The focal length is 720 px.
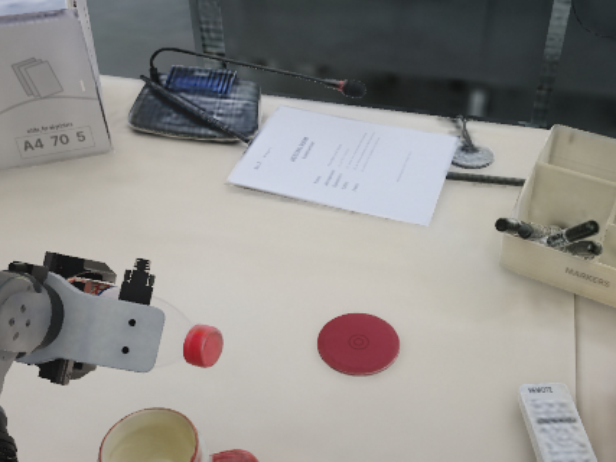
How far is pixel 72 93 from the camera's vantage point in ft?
3.353

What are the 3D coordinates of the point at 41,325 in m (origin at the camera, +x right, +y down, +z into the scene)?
(-0.175, 0.062, 0.469)

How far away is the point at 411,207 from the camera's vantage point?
0.963 m

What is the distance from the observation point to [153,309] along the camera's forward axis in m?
0.516

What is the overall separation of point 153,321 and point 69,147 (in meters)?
0.634

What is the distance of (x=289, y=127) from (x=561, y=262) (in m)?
0.466

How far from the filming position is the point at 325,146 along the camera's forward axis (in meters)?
1.062

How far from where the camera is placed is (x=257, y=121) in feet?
3.665

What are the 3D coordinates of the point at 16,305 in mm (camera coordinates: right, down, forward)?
(-179, 46, 440)

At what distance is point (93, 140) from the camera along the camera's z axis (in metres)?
1.075

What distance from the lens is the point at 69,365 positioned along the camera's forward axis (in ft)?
1.767

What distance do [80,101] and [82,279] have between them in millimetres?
499

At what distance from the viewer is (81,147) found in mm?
1075

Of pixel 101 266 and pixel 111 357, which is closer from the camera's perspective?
pixel 111 357

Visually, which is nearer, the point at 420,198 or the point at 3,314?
the point at 3,314

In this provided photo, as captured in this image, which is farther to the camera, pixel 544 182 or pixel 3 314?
pixel 544 182

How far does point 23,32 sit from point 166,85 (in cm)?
25.8

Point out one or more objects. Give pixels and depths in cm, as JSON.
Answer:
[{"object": "red round coaster", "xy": [367, 357], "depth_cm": 76.0}, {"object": "white paper sheet", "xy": [318, 145], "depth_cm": 106.5}, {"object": "conference microphone", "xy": [194, 87], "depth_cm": 115.0}, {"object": "white remote control", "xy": [544, 400], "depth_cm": 68.7}, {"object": "black rod", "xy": [488, 179], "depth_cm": 100.3}]
